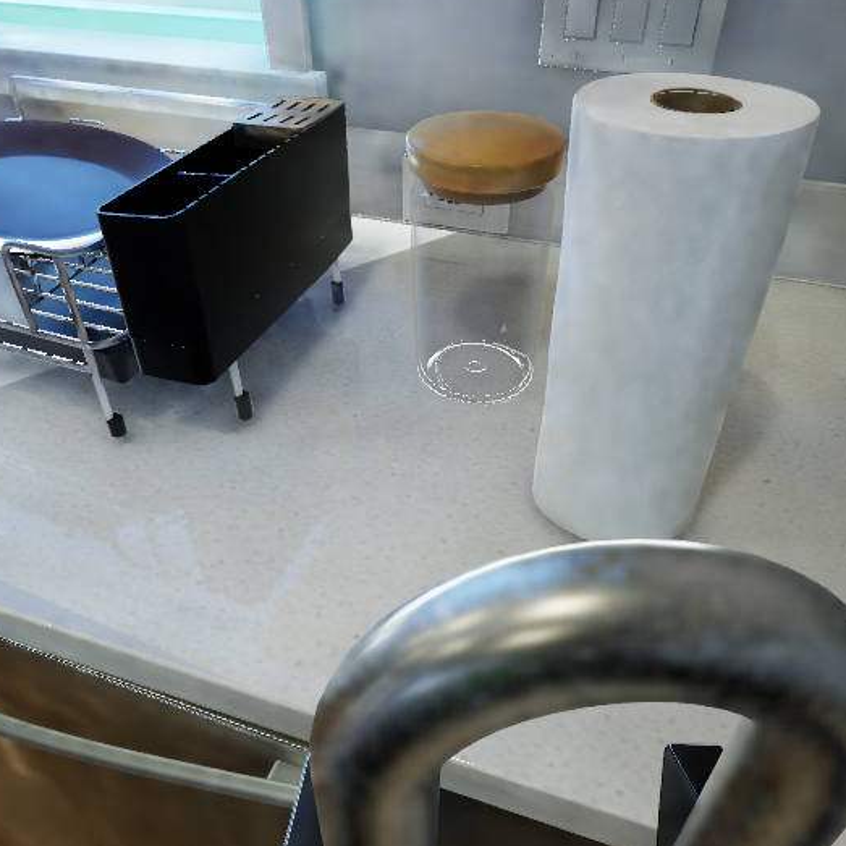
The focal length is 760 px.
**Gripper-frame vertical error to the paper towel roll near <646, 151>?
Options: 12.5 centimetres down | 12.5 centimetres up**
12.5 centimetres up

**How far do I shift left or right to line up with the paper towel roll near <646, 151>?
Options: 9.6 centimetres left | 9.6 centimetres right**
9.6 centimetres right

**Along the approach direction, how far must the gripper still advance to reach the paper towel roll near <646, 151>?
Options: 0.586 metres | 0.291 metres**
0.291 metres

